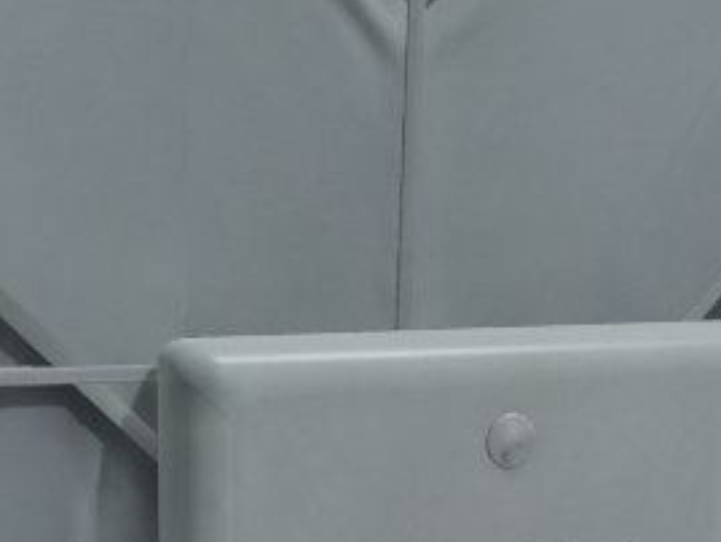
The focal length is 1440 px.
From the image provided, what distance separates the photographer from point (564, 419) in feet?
0.573

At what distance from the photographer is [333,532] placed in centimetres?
16.3

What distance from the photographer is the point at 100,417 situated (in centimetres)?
16.3

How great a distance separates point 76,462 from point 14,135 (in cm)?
3.5

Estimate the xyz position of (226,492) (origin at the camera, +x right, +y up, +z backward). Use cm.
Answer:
(-1.4, -2.4, -15.8)

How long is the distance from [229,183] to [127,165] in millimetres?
11

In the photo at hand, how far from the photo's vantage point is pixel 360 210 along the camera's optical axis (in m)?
0.172

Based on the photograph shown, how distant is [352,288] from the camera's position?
172 mm

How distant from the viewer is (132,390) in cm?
16.3

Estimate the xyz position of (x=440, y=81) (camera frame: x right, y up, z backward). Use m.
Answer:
(0.010, 0.022, -0.176)

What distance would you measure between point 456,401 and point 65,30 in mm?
58

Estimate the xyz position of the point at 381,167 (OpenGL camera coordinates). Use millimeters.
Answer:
(3, 12, -173)

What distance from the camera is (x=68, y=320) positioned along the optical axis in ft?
0.524

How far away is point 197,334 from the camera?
16.5cm

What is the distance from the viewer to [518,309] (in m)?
0.181
